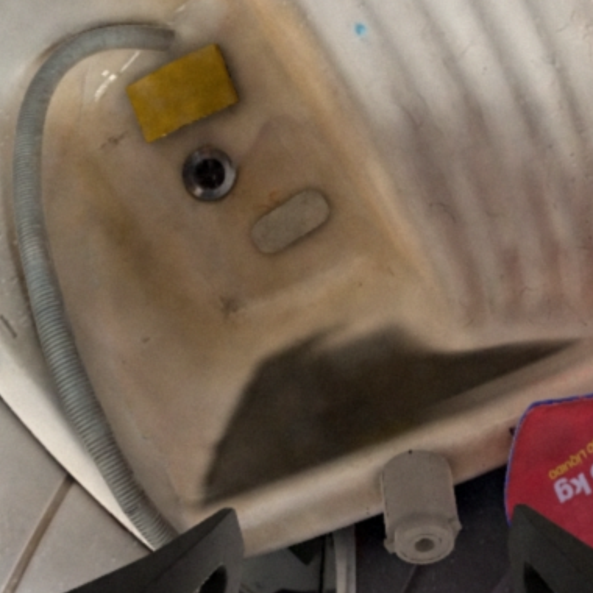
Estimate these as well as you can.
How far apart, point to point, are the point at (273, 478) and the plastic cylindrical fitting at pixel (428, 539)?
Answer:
5.2 inches.
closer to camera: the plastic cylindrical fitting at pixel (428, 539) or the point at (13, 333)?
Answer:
The plastic cylindrical fitting at pixel (428, 539).
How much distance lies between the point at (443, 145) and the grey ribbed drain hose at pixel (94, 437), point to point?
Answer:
12.1 inches.
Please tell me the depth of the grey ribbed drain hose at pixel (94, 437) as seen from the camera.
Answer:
11.9 inches.
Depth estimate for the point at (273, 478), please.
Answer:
13.1 inches.
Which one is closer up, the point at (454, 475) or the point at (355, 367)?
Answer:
The point at (454, 475).
